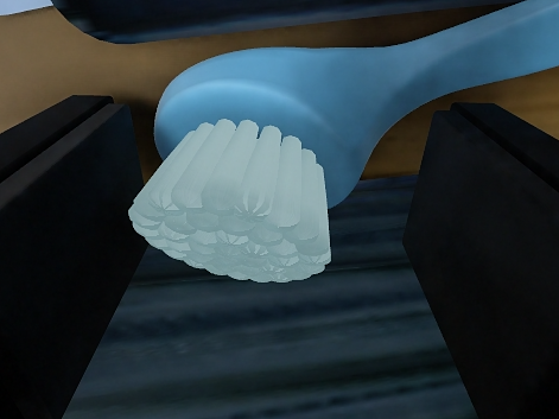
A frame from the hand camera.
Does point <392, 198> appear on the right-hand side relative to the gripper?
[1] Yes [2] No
[1] Yes
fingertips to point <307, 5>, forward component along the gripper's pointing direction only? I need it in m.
0.007 m
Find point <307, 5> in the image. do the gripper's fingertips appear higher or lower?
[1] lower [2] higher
[1] lower
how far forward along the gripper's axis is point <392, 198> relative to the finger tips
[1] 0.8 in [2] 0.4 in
[1] 0.8 in
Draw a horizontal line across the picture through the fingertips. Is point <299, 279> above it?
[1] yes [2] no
[2] no
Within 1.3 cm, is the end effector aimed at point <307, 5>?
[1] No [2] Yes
[1] No
